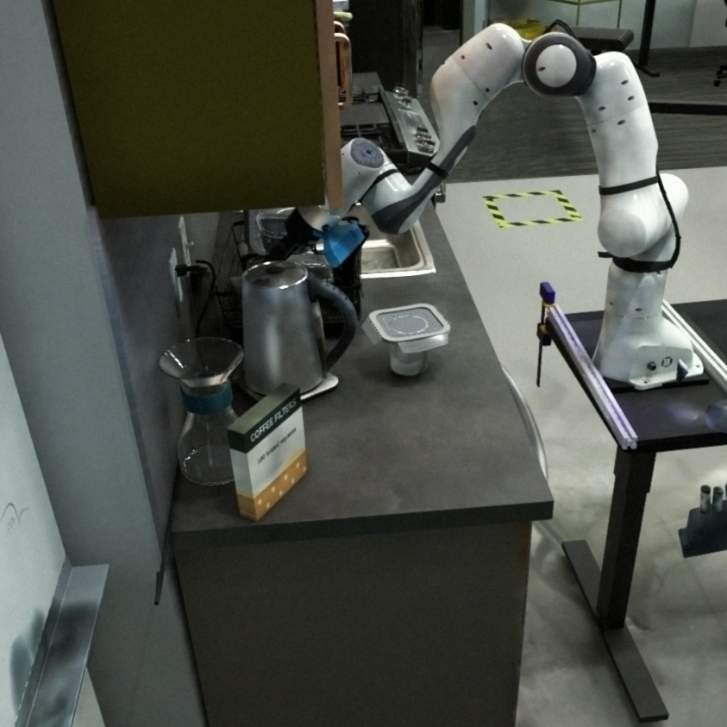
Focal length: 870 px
Of the glass coffee carafe at (x=191, y=363) and the surface at (x=103, y=228), which has the smaller depth? Use a full sentence.
Between the glass coffee carafe at (x=191, y=363) and the surface at (x=103, y=228), the lens is nearest to the surface at (x=103, y=228).

In this image, which is closer: the surface at (x=424, y=119) or the surface at (x=634, y=379)? Use a full sentence.
Depth-wise, of the surface at (x=424, y=119) and the surface at (x=634, y=379), the nearer is the surface at (x=634, y=379).

How much distance separates the camera from the silver metal kettle at (x=295, y=333), in feet? Use a full sentence.
From where the picture was taken, the silver metal kettle at (x=295, y=333) is about 5.2 feet away.

